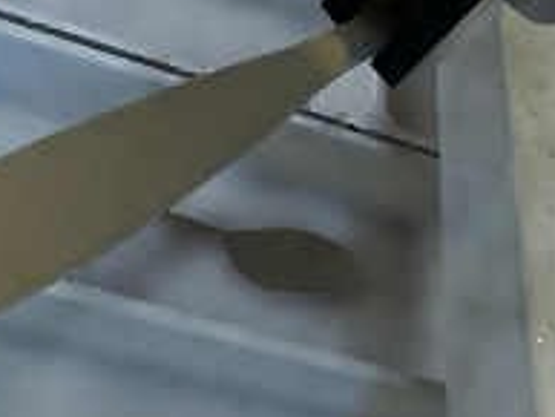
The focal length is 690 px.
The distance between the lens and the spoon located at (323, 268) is three hundred sixty-one millimetres.
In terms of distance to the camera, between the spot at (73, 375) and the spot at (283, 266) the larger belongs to the spot at (283, 266).
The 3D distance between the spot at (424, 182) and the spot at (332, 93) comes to eighty-three millimetres.
